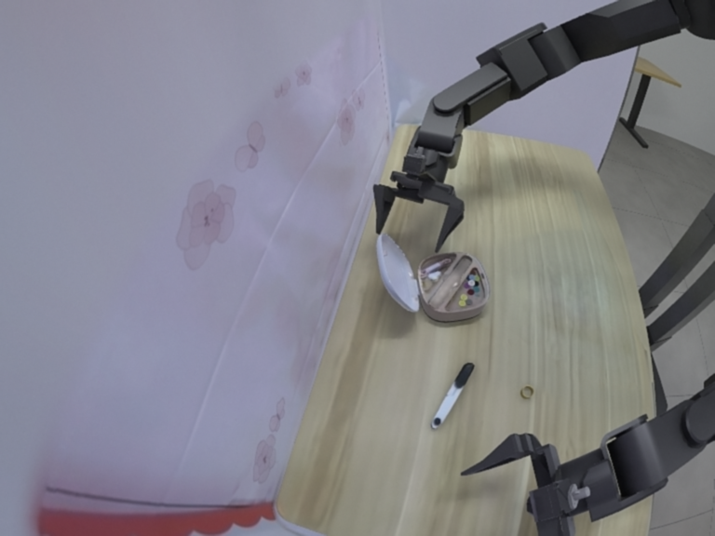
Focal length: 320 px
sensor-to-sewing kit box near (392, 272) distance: 49 cm
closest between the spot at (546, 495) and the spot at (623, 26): the spot at (546, 495)
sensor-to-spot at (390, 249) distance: 51 cm
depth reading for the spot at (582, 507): 17 cm
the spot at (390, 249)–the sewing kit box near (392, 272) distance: 4 cm
